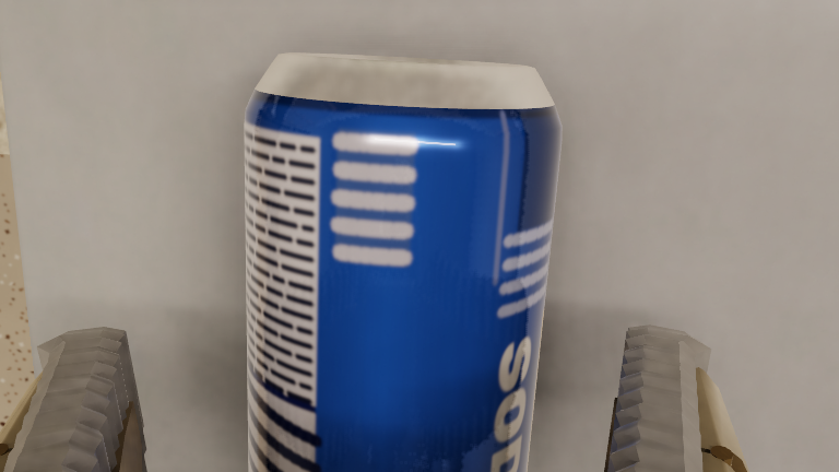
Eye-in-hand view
lateral/vertical alignment correction for point 246,403
[cm] Tell me briefly.
It needs 4.1 cm left and 3.6 cm down.

how far is the hand from point 143,247 at the finger tips
[cm] Tell me briefly.
About 7.5 cm.

With 5.8 cm more along my pointing direction, would I still be short of point 56,120? Reply YES or NO.
NO

Which way should the end effector shift to line up with point 56,120, left or right? Tell me briefly.
Left.

how far do I still have to push forward to be even with point 246,403
[cm] Tell me briefly.
Roughly 2.8 cm ahead of the tips.

wrist view, fingers at point 56,120, up or down? Tell me briefly.
Up, as the camera sees it.

